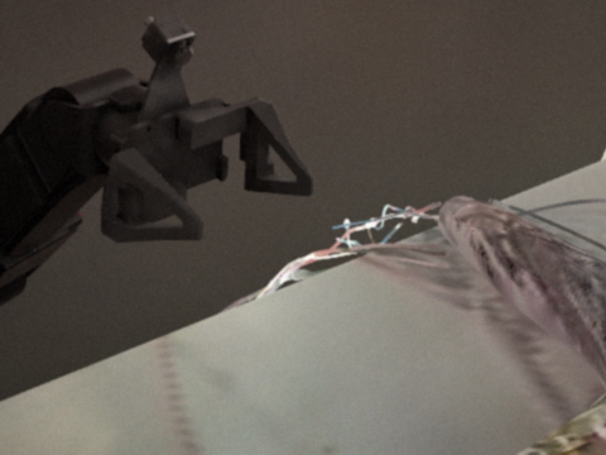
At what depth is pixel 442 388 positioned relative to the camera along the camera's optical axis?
58.4 centimetres

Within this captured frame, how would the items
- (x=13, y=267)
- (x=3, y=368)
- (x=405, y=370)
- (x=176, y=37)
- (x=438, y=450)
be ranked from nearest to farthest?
1. (x=438, y=450)
2. (x=405, y=370)
3. (x=176, y=37)
4. (x=13, y=267)
5. (x=3, y=368)

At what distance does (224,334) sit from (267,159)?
734mm

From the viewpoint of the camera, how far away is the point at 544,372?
1.937 ft

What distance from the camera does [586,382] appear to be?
0.583 meters

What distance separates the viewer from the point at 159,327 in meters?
3.212

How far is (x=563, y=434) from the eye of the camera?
0.487 metres

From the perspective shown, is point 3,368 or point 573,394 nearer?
point 573,394

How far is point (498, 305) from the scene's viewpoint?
2.093 ft

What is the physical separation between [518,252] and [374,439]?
101 millimetres

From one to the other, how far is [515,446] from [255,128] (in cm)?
81.0

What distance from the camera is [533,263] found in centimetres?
61.4

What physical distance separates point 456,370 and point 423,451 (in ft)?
0.172

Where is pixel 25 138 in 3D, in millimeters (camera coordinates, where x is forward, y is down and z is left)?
(1422, -68, 213)

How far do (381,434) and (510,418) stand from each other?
0.040 meters

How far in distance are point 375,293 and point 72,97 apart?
0.740 metres

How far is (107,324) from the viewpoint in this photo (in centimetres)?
323.8

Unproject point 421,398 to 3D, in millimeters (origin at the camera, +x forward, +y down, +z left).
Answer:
(579, 53, -37)

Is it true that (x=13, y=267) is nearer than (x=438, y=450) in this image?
No

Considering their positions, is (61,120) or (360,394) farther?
(61,120)

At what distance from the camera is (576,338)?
0.585m

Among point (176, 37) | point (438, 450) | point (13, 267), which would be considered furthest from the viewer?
point (13, 267)

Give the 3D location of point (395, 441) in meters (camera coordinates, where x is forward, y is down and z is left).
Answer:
(0.555, 0.064, -0.028)
